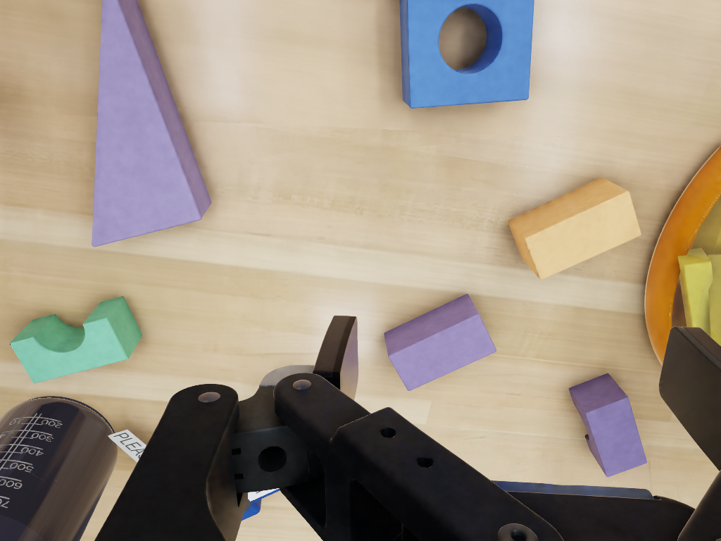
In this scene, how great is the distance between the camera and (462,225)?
16.24 inches

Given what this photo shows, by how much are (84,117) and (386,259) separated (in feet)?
0.76

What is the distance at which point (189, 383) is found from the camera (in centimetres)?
45.4

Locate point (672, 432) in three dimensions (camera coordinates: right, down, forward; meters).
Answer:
(0.287, 0.149, 0.506)

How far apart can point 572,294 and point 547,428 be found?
134 mm

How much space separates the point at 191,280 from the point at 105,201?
3.59 inches

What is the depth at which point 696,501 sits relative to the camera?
1.784 feet

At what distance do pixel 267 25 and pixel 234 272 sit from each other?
175 millimetres

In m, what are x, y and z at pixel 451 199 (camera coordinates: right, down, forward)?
(0.067, -0.052, 0.404)

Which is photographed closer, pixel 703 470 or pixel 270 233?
pixel 270 233

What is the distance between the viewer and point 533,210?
15.98 inches

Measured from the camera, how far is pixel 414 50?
327mm

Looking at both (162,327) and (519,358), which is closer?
(162,327)

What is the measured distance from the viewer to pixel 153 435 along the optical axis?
9.8 cm

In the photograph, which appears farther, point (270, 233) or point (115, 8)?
point (270, 233)

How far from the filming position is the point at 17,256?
0.40 meters

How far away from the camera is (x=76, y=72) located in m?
0.35
